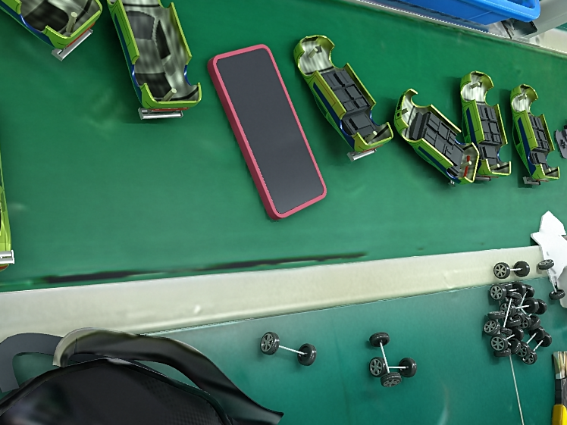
From the look of it, the green car shell at (x=425, y=132) is 87.6 centimetres from the camera.
The depth of pixel (x=381, y=176) is 85.5 centimetres.
Relative to the camera, the phone at (x=260, y=115) sits at a depth of 73.8 centimetres.
In this image, the depth of pixel (x=234, y=328) is roughly 66.3 centimetres.
Looking through the camera, pixel (x=17, y=271) is about 55.4 centimetres away.
Given pixel (x=83, y=198) and pixel (x=213, y=170), the farther one from the lens is pixel (x=213, y=170).
The distance between the lens and pixel (x=452, y=134) is 90.7 centimetres.
The real-world distance between pixel (x=83, y=198) and the green car shell at (x=425, y=132) is approximately 43.3 centimetres.
